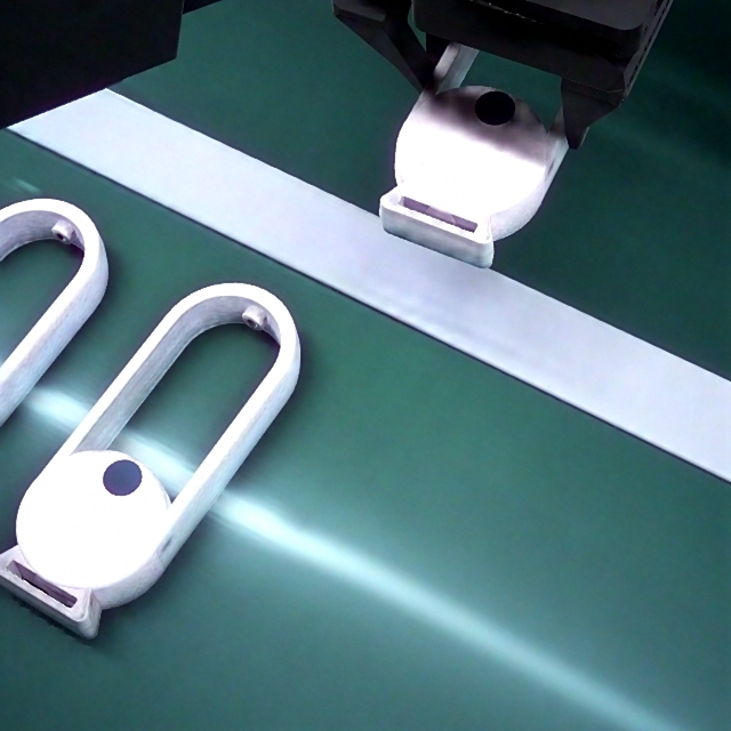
Relative to the camera, the white belt strip at (581, 345) sits at a depth of 58 cm.
Relative to the camera, the point at (169, 74) sits at a depth of 67 cm.
Between the dark dot sticker at (117, 483) and the point at (618, 65), the more distant from the lens is the dark dot sticker at (117, 483).
Relative to the camera, the point at (71, 444) sits at a depth of 55 cm.
